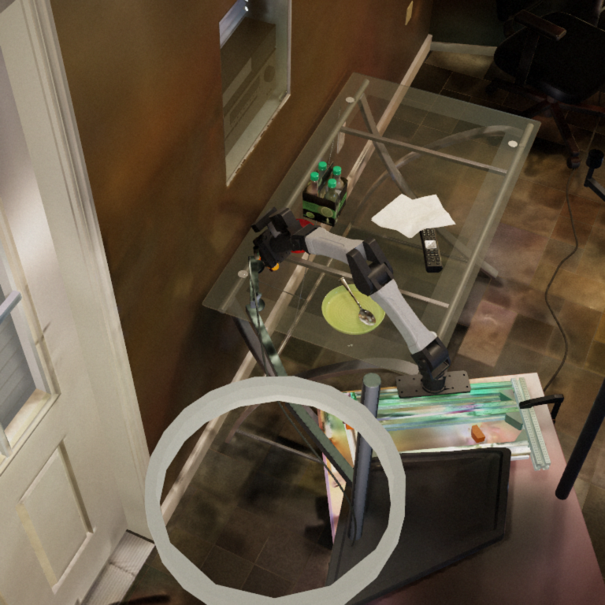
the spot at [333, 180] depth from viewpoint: 9.5 ft.
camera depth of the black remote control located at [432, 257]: 9.5 ft.
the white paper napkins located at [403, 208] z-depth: 10.0 ft.
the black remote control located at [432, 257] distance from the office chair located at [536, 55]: 5.6 ft.
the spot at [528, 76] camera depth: 13.4 ft.
